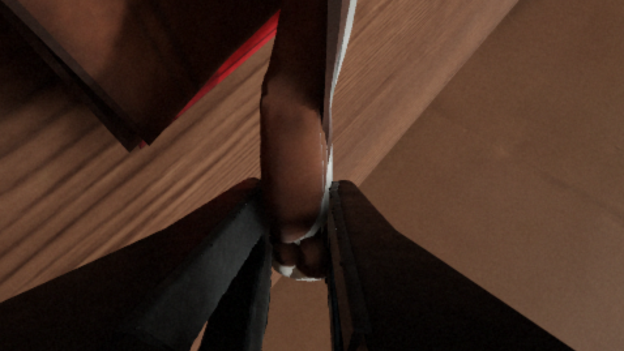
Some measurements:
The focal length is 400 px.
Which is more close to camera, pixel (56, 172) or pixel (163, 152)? Pixel (56, 172)
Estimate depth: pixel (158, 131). 4.1 in
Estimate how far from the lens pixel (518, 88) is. 21.9 in
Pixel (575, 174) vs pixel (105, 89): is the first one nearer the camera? No
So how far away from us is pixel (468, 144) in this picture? 19.8 in
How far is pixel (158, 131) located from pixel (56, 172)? 1.5 in
